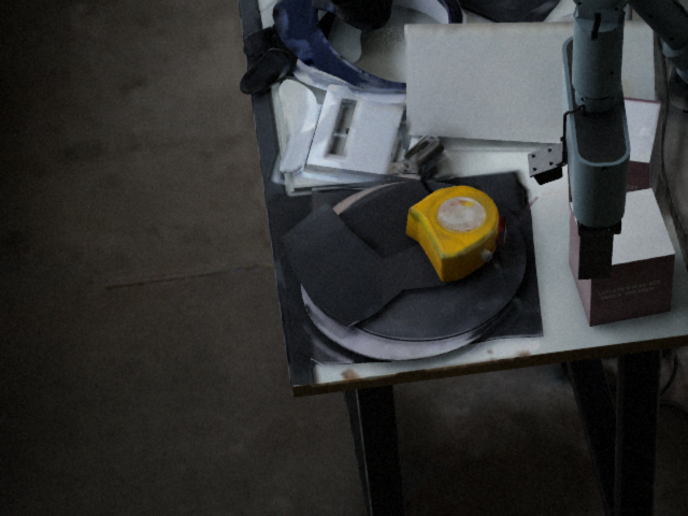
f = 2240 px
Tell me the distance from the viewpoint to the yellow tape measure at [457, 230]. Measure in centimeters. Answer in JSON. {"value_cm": 226}
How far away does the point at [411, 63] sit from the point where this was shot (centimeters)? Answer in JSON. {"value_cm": 241}
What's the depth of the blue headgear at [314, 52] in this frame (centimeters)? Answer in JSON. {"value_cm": 248}
